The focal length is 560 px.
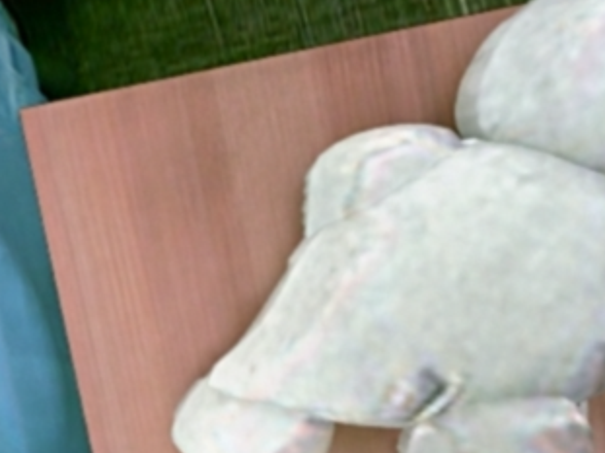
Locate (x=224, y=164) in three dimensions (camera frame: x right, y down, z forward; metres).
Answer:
(-0.028, -0.023, 0.253)

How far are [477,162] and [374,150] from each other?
0.119ft

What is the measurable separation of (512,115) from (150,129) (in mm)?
152

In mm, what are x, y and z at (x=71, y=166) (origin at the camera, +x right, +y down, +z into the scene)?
(-91, -21, 270)

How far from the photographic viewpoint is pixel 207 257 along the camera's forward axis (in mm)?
249

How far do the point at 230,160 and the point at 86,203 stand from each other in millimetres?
64

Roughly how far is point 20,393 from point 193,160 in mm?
302

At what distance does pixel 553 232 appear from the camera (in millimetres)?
153

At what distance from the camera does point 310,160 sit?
0.798ft

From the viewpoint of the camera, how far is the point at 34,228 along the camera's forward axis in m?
0.56

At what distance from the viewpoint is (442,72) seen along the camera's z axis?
23.3 cm

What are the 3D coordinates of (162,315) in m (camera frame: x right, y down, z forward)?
(-0.056, 0.040, 0.251)

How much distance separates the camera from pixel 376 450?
0.22 metres

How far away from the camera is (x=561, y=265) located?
0.491 feet

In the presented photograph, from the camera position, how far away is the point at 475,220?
0.16 m

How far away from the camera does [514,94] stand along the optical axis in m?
0.18

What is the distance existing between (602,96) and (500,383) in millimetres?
88
